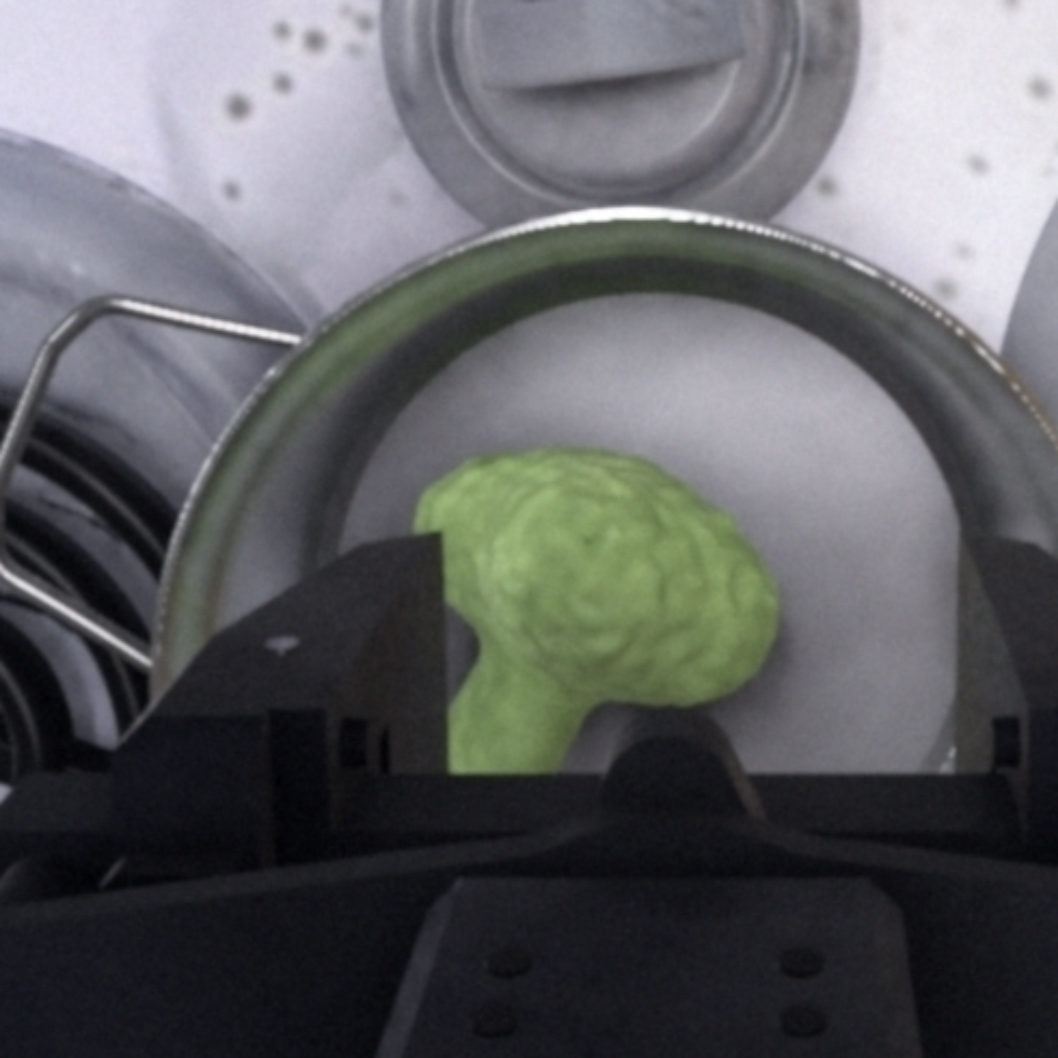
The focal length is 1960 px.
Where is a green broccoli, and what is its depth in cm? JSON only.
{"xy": [573, 625], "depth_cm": 19.2}
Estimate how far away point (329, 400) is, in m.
0.210
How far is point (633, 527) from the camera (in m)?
0.195
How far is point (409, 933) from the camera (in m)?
0.121
